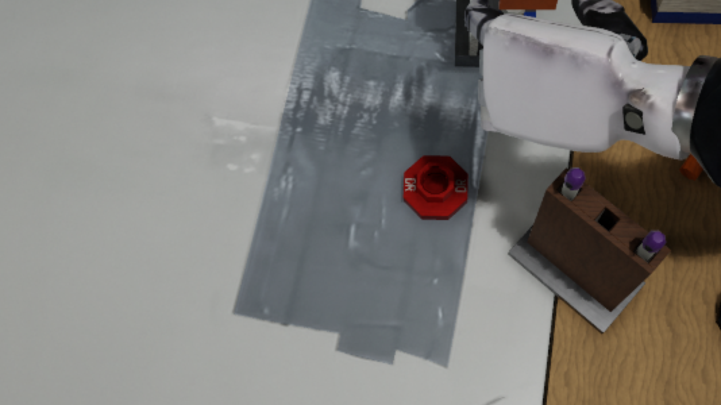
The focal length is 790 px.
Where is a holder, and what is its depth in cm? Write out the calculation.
Pixel: (431, 185)
Edges: (404, 187), (468, 187)
Size in the image = 468 - 404 = 64 px
Actual size ~ 5.6 cm
Distance from the camera = focal length * actual size / size in the image = 790 * 5.6 / 64 = 69.1 cm
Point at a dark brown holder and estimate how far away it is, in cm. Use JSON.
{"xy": [558, 249], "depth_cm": 62.0}
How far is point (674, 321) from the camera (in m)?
0.644
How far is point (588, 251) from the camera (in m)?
0.575
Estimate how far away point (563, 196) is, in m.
0.541
